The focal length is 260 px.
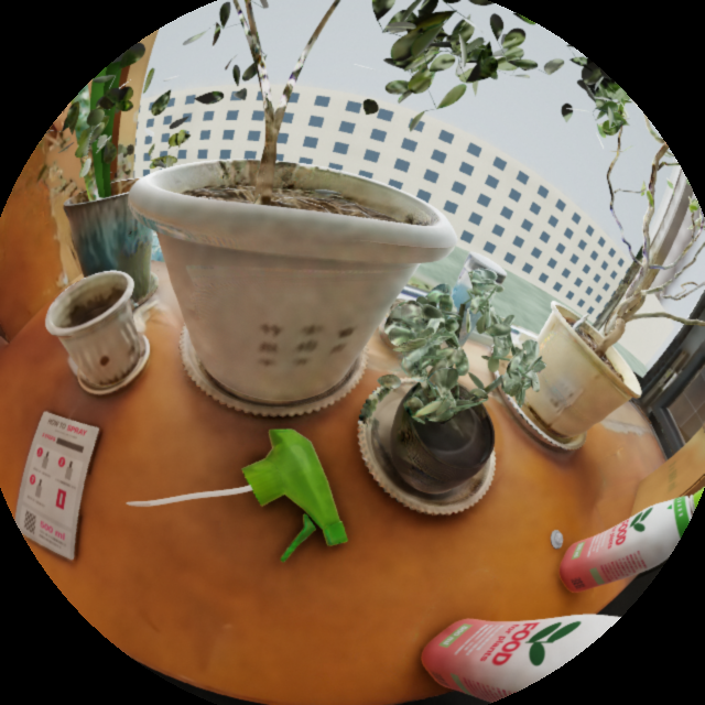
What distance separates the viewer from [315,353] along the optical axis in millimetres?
179

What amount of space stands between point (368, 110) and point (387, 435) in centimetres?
29.9

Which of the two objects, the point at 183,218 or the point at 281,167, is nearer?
the point at 183,218

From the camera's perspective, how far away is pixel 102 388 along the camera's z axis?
173 millimetres

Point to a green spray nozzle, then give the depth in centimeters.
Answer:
[305, 477], 16.9 centimeters

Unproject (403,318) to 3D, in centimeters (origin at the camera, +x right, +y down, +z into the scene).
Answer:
(3.5, -2.3, 17.5)

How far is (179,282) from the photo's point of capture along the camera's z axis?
5.46 inches

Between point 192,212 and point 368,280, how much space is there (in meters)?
0.097

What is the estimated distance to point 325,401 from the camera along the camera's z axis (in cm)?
23.6

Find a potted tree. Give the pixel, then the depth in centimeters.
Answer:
(574, 376), 25.3 centimeters

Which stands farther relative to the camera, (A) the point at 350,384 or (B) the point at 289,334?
(A) the point at 350,384

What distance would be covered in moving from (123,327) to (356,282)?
216 mm

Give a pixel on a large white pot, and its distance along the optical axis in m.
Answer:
(247, 232), 0.087 m

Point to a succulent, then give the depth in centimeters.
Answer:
(431,448), 19.8 centimeters

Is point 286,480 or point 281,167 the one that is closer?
point 286,480

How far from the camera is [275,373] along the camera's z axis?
18.8 cm

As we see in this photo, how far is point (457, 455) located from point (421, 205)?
0.232 meters

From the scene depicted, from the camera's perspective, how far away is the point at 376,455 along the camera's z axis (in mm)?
226

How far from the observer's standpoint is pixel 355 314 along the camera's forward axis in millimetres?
164

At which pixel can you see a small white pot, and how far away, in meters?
(77, 312), 0.162 meters

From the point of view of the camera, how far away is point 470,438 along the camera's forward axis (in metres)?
0.214

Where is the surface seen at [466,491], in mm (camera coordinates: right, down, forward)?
(110, 135, 210)
